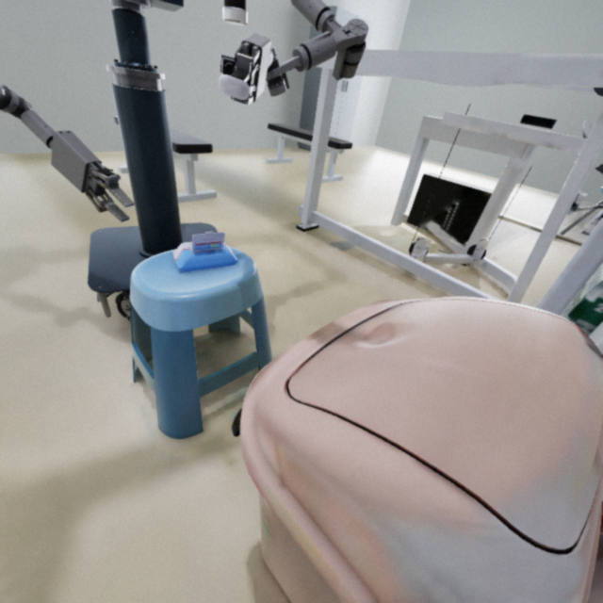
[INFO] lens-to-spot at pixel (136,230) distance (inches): 54.0
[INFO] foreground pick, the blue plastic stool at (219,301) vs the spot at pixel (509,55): blue plastic stool at (219,301)
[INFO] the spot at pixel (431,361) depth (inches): 13.6
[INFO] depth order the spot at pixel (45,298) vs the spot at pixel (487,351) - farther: spot at pixel (45,298)
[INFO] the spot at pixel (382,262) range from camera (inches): 79.4
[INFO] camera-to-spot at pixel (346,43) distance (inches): 32.0
